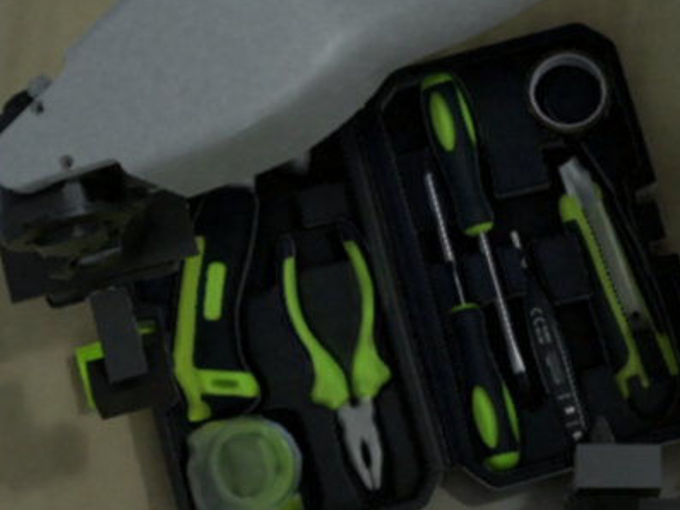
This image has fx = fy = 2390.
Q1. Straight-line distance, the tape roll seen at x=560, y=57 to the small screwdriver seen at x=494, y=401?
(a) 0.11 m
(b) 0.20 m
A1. (b) 0.20 m

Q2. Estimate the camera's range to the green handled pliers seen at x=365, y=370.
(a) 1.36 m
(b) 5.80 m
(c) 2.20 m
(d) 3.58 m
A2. (a) 1.36 m

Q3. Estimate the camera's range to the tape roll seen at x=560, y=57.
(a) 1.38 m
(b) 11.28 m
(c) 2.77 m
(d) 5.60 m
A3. (a) 1.38 m

